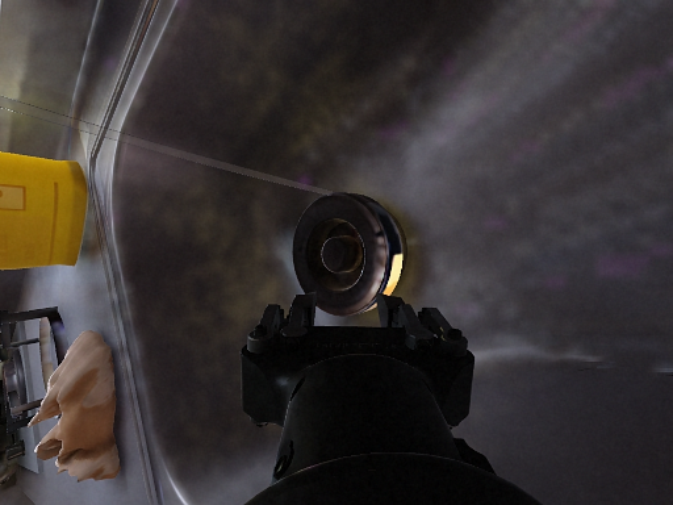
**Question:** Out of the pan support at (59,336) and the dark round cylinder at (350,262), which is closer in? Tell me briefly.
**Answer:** The dark round cylinder, I think.

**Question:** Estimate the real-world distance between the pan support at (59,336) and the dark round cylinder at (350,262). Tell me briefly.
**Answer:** It comes to 0.496 m.

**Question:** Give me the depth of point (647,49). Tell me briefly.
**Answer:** That's 0.149 m.

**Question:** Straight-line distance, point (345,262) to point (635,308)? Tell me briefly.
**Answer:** That's roughly 0.233 m.

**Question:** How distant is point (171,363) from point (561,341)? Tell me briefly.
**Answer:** Roughly 0.359 m.

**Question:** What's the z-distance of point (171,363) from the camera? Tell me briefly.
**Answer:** I'd estimate 0.315 m.

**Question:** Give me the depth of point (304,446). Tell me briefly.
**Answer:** I'd say 0.064 m.

